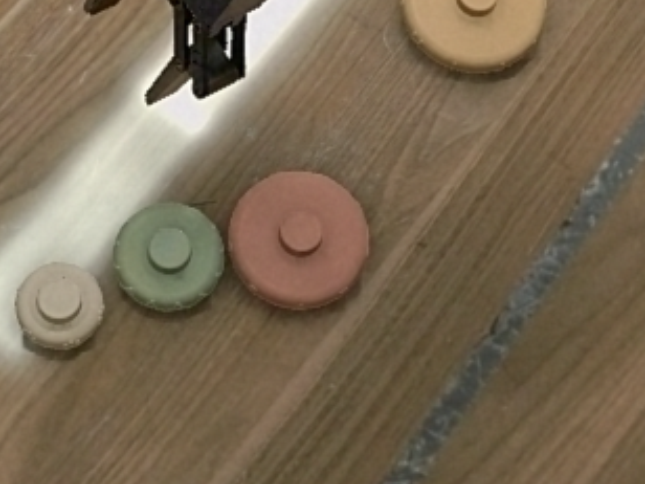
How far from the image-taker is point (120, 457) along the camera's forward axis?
3.954 feet

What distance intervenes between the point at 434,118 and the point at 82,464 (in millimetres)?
306

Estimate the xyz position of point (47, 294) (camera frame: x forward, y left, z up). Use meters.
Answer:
(1.200, 0.161, -0.030)

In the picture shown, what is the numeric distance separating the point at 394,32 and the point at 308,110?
77 mm

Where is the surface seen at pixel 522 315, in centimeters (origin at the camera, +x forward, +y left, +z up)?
(125.5, -12.2, -4.5)

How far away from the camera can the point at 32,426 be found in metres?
1.205

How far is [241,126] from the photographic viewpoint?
49.99 inches

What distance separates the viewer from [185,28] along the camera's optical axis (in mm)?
1101

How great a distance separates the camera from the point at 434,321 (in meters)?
1.248

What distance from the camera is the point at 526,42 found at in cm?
128.8

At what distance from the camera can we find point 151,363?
122.3 centimetres

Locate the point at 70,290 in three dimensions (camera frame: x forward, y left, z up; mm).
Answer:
(1202, 148, -28)

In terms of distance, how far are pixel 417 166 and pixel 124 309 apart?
20.3cm

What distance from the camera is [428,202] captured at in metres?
1.269

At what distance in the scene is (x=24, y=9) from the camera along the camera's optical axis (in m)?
1.276
